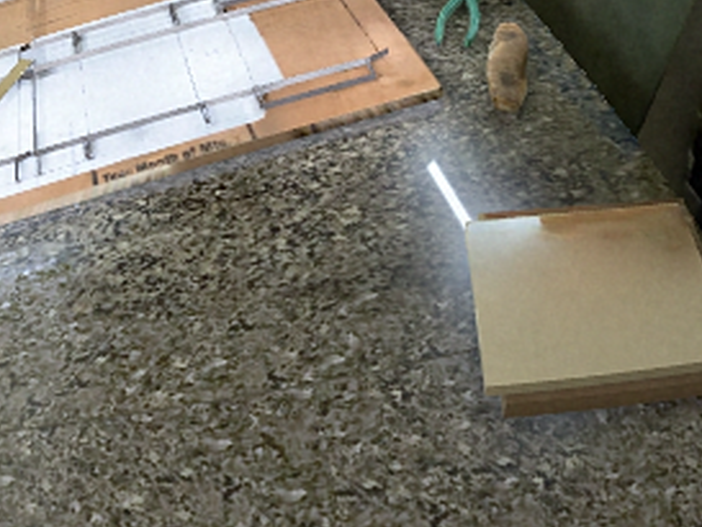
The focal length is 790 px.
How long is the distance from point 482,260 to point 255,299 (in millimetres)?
202

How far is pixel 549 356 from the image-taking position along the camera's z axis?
23.14 inches

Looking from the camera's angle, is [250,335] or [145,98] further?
[145,98]

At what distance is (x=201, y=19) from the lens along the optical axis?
38.42 inches

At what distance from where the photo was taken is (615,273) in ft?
2.076

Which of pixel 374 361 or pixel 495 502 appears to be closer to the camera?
pixel 495 502

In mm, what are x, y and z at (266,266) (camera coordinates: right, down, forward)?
(-78, 3, 721)

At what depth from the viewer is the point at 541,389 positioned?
58.3 cm

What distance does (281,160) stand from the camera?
81.6cm

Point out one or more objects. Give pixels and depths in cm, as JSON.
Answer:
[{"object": "board", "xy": [153, 91], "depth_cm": 89.2}, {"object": "brown lumpy block", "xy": [515, 39], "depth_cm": 87.5}]

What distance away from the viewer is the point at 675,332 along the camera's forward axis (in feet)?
1.930

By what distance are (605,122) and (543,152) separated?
0.296 ft

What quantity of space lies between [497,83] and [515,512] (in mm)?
472

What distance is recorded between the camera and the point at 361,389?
628 mm

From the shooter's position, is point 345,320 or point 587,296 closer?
point 587,296

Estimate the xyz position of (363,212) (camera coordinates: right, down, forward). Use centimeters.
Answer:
(1.2, -5.0, 75.7)

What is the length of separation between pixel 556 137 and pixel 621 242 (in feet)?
0.630

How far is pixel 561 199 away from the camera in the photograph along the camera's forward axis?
74.7 cm
